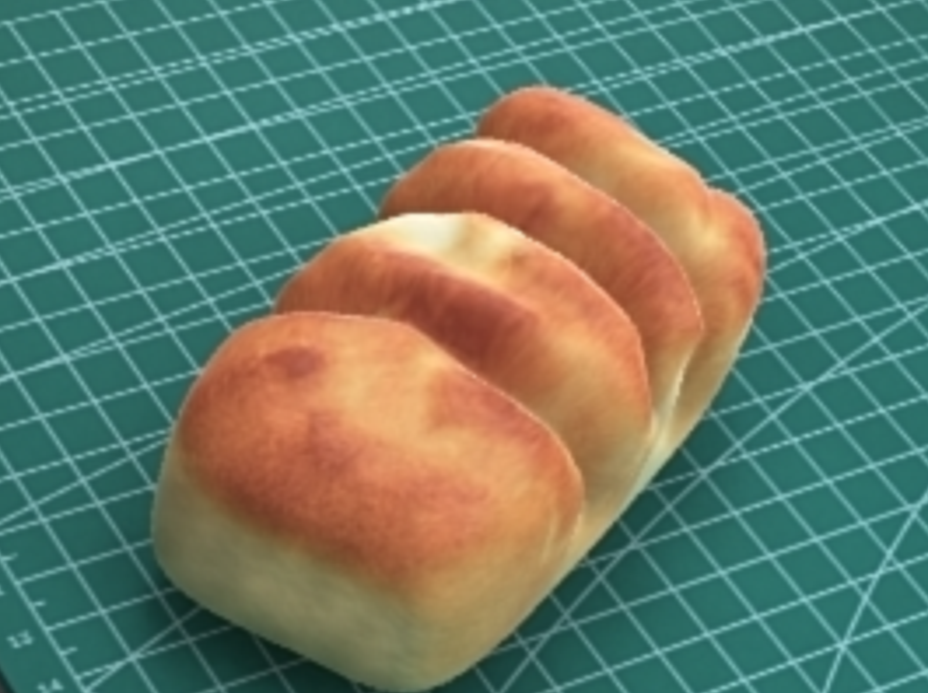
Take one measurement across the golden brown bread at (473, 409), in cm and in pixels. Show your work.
Physical span ≈ 6.3 cm
Endpoints: (312, 260), (605, 530)
Apparent span = sqrt((605 - 312)^2 + (530 - 260)^2) = 398 px
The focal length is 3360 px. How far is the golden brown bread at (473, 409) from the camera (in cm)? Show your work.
Distance = focal length * physical span / apparent span = 3360 * 6.3 / 398 = 53.2 cm
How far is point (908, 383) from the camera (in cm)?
58.8
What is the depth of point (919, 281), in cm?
60.8
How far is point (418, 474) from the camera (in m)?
0.490
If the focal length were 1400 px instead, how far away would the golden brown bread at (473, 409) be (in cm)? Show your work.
Distance = focal length * physical span / apparent span = 1400 * 6.3 / 398 = 22.2 cm
